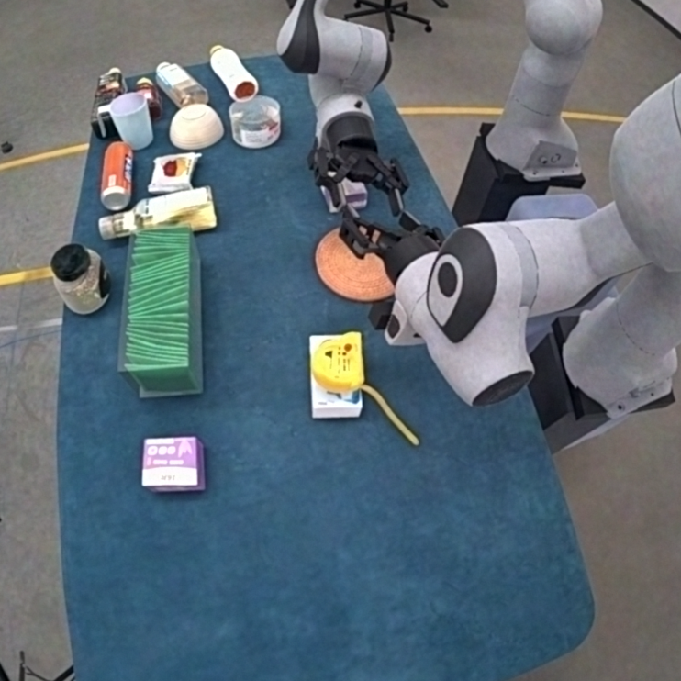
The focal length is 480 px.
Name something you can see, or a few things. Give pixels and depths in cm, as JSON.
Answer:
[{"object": "purple box", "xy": [178, 458], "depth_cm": 56.3}, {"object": "jar", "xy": [92, 285], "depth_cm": 64.9}, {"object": "white packet", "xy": [175, 181], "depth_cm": 80.4}, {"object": "yellow tape measure", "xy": [335, 358], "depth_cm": 61.0}]

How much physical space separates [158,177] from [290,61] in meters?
0.34

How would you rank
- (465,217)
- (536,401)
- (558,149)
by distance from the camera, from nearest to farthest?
(536,401) < (558,149) < (465,217)

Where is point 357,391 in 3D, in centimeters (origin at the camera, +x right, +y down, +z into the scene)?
(2.3, 6.7, 63.0)

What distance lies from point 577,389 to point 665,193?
53.6 centimetres

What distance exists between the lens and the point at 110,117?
2.781 ft

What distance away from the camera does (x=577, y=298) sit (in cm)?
43.6

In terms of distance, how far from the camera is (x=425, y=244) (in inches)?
21.71

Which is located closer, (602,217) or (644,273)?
(602,217)

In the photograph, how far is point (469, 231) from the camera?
40.6 centimetres

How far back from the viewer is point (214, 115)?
87.8 centimetres

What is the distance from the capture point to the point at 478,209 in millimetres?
1013

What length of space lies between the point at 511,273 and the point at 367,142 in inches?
15.37

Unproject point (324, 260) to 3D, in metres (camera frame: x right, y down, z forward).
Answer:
(-0.026, -0.130, 0.764)

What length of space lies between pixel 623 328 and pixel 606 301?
10.3 cm

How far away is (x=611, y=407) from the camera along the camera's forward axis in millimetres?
654

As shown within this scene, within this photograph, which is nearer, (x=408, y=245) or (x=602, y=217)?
(x=602, y=217)

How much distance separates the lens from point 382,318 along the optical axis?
1.913 ft
